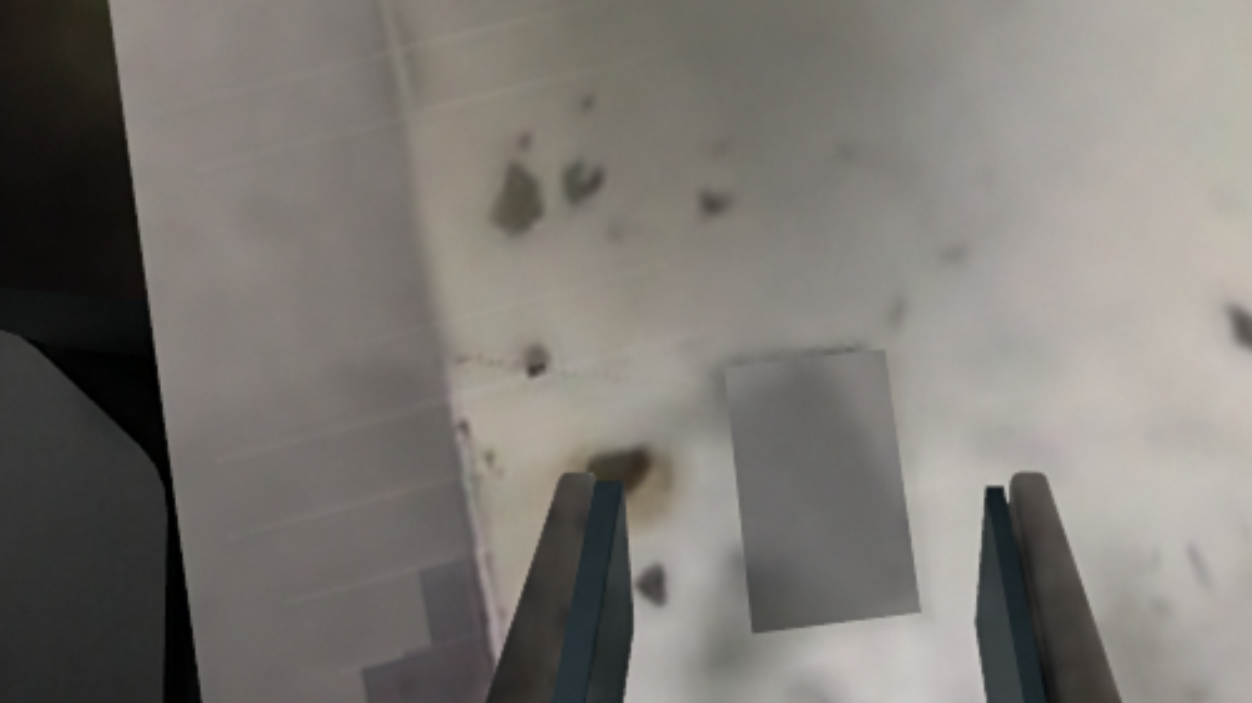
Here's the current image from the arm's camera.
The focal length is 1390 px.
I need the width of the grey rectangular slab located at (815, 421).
2.1 cm

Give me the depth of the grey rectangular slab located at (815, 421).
17.8 cm

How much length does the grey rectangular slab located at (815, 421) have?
3.3 cm

